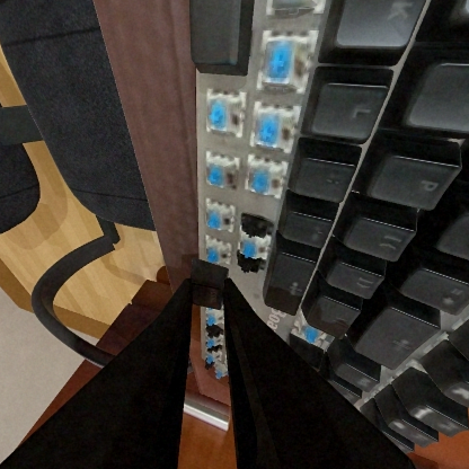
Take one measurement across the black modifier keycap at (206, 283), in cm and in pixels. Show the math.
Physical size ≈ 2.2 cm
Endpoints: (202, 306), (211, 262)
Apparent size = √((211 - 202)² + (306 - 262)²) = 45 px
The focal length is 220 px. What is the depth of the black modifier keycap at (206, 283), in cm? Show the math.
Distance = focal length · physical size / apparent size = 220 · 2.2 / 45 = 10.8 cm
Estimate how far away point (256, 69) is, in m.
0.073
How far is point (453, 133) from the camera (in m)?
0.049
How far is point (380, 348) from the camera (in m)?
0.084
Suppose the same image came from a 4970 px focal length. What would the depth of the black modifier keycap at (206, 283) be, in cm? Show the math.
Distance = focal length · physical size / apparent size = 4970 · 2.2 / 45 = 243.0 cm
